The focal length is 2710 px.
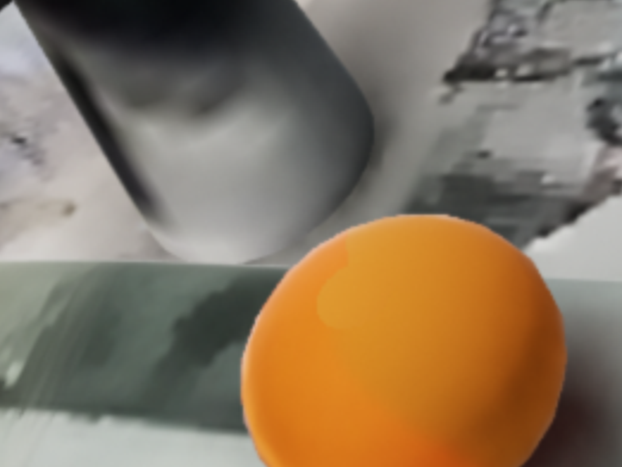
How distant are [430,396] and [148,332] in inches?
2.37

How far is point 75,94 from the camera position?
2.099ft

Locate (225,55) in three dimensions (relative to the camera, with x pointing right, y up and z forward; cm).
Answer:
(-2.0, 4.1, 62.6)

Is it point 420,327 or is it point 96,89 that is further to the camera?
point 96,89

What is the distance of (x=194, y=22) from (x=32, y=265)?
11.64 inches

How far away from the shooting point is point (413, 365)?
258 millimetres

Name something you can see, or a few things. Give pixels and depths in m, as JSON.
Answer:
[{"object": "orange ball", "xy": [406, 363], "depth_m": 0.258}]

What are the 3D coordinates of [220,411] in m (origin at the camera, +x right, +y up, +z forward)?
(-0.010, -0.019, 0.297)

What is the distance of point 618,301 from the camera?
0.283 m

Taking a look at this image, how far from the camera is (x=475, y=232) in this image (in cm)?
27.0

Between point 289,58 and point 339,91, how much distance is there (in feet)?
0.075

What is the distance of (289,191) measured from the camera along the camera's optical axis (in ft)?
2.140

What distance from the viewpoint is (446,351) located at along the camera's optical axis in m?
0.258

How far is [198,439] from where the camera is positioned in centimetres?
29.5

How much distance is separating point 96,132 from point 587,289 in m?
0.372

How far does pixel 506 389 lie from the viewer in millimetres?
259

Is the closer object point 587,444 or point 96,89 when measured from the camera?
point 587,444

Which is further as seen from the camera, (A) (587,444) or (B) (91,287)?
(B) (91,287)
